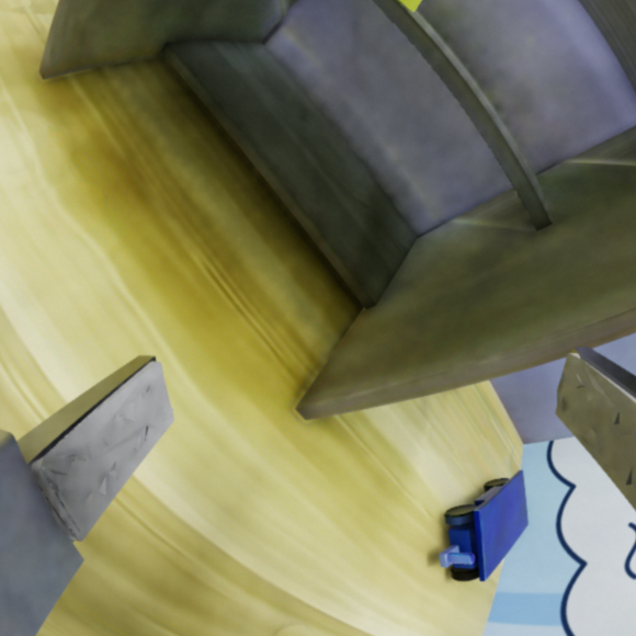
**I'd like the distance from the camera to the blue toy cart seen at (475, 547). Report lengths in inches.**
10.1 inches

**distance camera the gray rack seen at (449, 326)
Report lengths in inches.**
7.1 inches

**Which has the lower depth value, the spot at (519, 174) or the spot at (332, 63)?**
the spot at (519, 174)

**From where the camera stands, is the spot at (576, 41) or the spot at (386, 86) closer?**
the spot at (576, 41)

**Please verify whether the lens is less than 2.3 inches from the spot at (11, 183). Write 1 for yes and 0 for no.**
0

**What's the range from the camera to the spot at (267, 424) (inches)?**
8.2 inches

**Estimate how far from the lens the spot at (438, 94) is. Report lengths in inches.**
11.5 inches

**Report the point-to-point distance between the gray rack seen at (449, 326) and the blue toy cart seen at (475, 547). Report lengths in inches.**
9.2 inches

